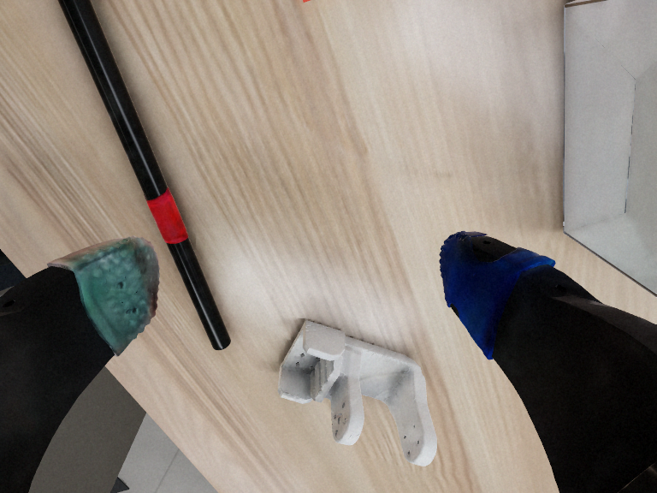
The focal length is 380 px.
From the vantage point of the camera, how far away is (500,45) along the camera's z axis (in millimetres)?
171

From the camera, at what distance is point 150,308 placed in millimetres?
110

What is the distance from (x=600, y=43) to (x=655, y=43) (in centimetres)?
2.7

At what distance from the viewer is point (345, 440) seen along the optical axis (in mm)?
196

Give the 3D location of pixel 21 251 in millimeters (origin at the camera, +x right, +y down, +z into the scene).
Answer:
(-166, 3, 207)

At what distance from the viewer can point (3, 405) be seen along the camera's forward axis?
0.244 ft

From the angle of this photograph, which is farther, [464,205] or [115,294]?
[464,205]

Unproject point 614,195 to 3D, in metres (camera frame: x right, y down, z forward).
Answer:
(0.126, -0.022, 0.168)

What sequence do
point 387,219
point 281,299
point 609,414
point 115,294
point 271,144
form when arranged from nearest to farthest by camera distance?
point 609,414 → point 115,294 → point 271,144 → point 387,219 → point 281,299

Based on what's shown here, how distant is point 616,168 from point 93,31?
0.731 ft

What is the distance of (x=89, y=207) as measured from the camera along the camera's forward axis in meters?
0.197

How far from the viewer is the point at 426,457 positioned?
0.675ft

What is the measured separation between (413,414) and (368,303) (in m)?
0.069

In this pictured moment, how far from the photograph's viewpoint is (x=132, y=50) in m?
0.166

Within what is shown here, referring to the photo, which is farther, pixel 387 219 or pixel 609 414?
pixel 387 219

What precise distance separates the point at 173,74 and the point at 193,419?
22.6cm

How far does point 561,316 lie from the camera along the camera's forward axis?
0.075m
